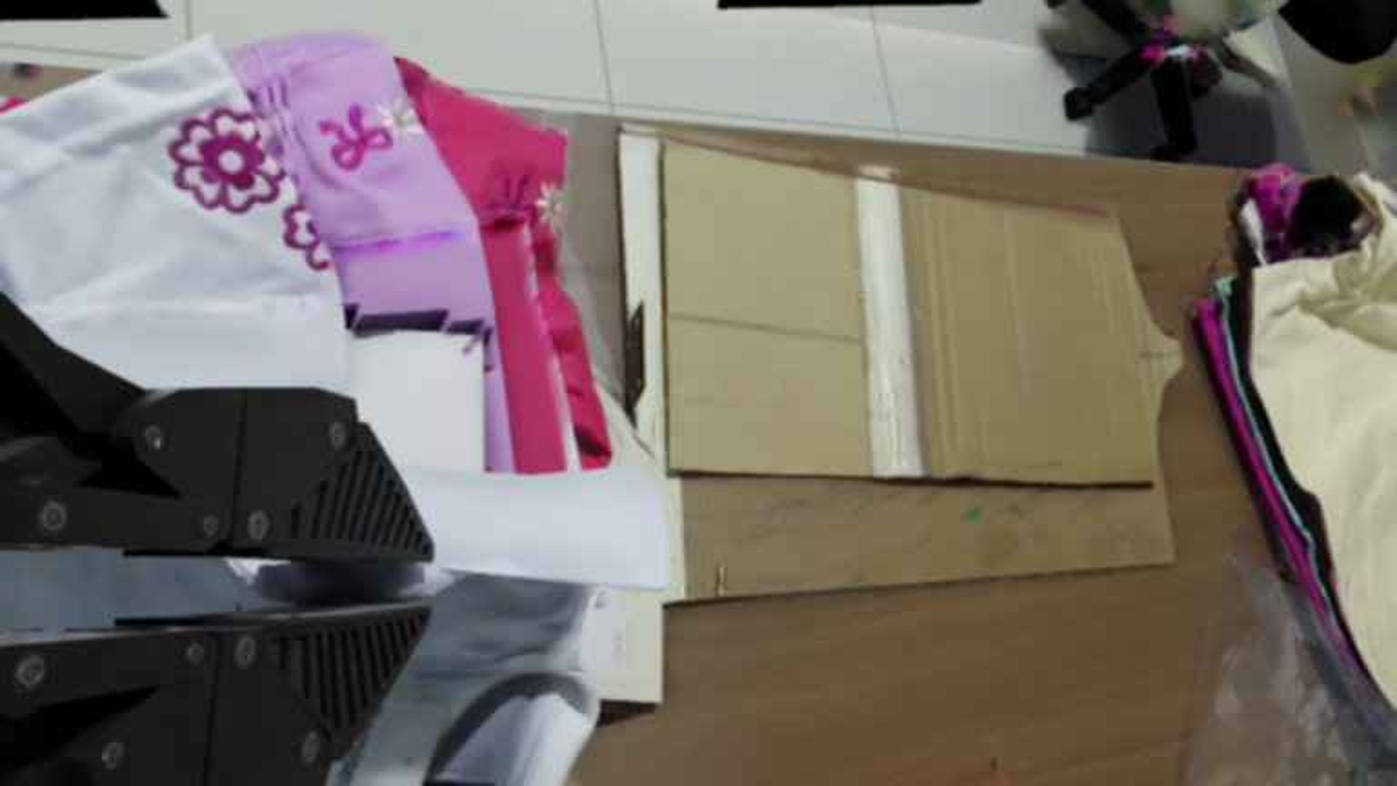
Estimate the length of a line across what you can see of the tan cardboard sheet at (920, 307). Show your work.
True size ≈ 18.7 cm
Opposite edges: (915, 476), (924, 191)
Size in the image = sqrt((924 - 915)^2 + (476 - 191)^2) = 285 px
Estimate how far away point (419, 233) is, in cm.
36.7
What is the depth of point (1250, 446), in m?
0.677
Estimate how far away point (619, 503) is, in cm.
24.4
